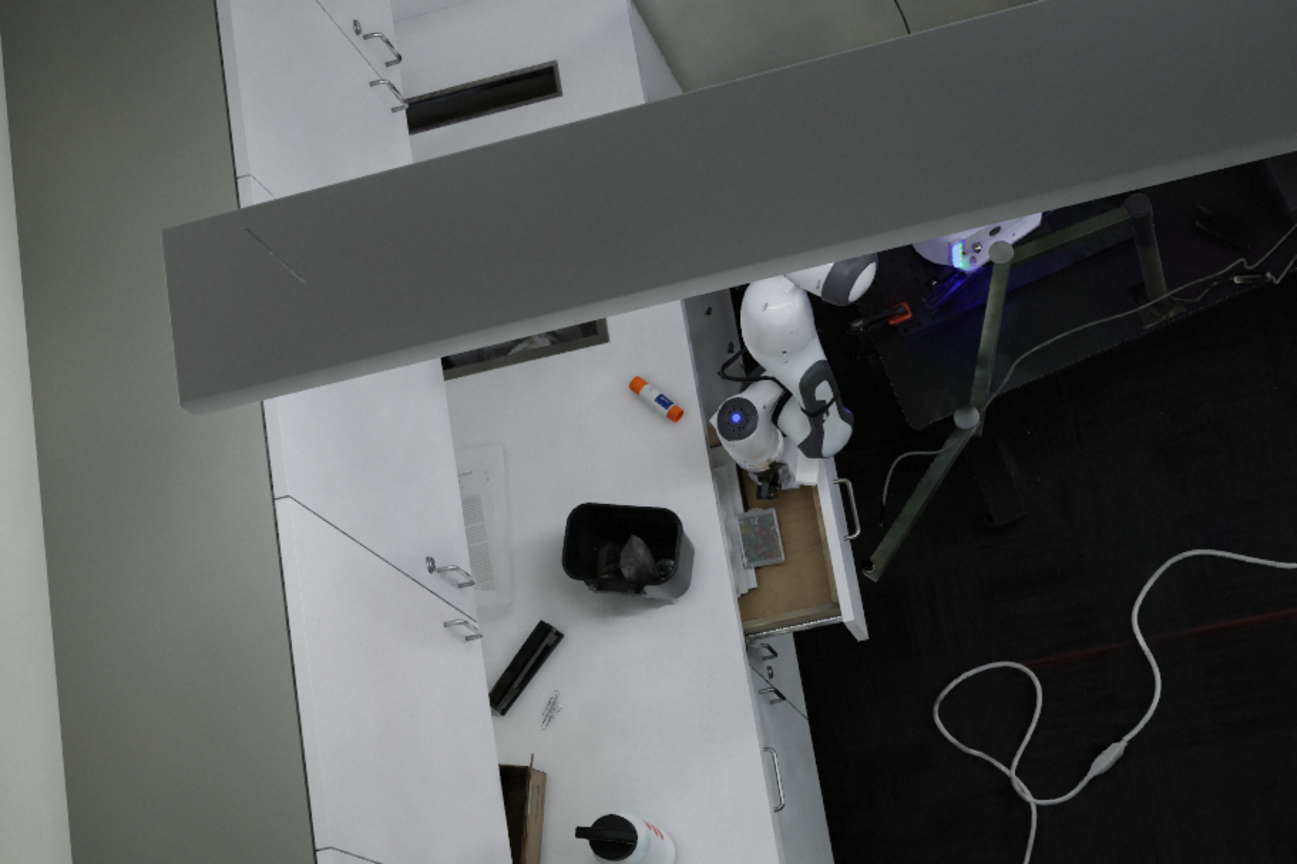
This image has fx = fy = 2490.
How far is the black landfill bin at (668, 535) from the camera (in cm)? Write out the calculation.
True size ≈ 22.3 cm
Edges: (563, 544), (694, 555)
Size in the image = √((694 − 563)² + (555 − 544)²) = 131 px
Depth = focal length × true size ÷ size in the image = 2490 × 22.3 ÷ 131 = 423.9 cm
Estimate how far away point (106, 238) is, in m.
3.166
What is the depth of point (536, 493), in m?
4.232
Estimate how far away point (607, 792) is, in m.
4.060
